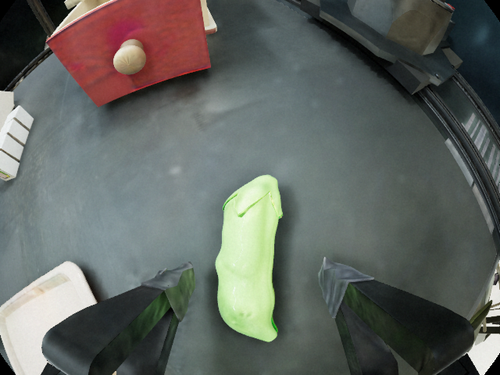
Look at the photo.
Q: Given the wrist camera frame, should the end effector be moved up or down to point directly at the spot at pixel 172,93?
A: up
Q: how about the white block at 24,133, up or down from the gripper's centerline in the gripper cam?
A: up
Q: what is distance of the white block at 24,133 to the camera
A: ~5.8 in
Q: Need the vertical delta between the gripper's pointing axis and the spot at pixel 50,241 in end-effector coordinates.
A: down 0.5 in
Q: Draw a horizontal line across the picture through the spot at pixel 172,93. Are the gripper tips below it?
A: yes
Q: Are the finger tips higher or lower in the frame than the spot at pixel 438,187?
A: lower
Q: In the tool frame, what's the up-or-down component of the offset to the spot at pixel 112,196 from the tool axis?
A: up 0.8 in
